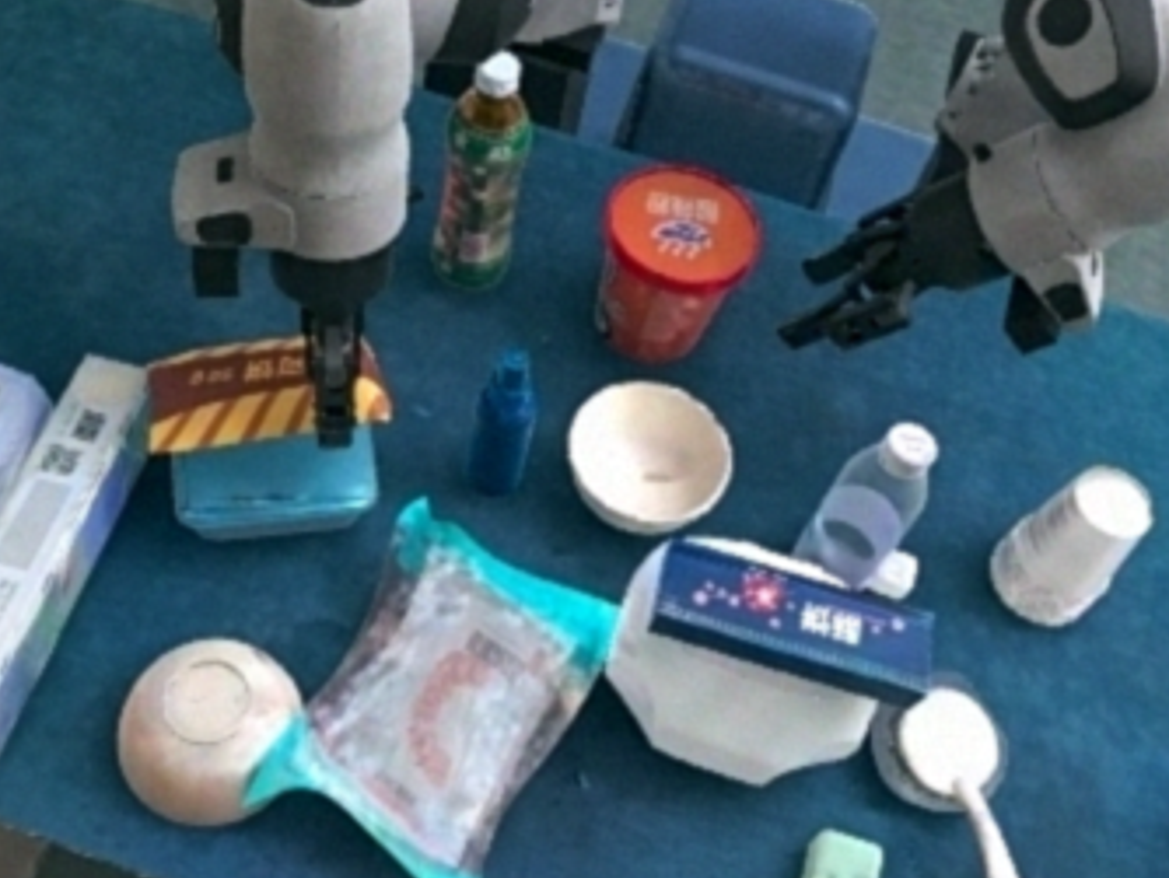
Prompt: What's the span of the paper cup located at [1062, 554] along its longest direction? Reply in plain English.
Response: About 10 centimeters, I think.

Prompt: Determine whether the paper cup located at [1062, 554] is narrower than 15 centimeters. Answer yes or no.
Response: Yes.

